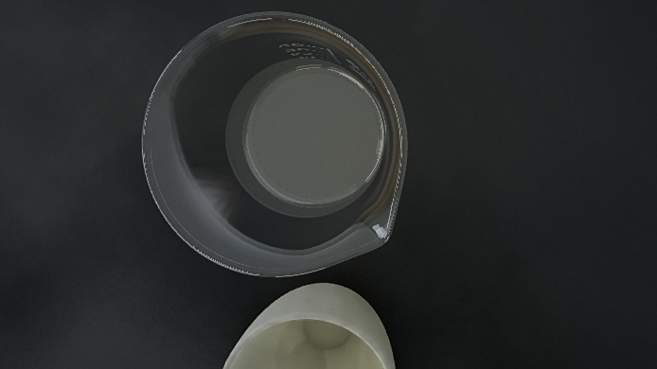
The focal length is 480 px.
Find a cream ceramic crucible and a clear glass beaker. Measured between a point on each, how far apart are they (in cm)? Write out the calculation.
Cream ceramic crucible: at (318, 363), depth ≈ 15.2 cm
Clear glass beaker: at (288, 167), depth ≈ 13.3 cm
Difference in the image plane ≈ 6.3 cm
Depth difference = 15.2 - 13.3 = 1.9 cm
Total distance = √(difference in the image plane² + depth difference²) = √(6.3² + 1.9²) = 6.6 cm
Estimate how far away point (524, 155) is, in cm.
15.5
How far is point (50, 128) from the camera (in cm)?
15.5
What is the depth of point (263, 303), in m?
0.157
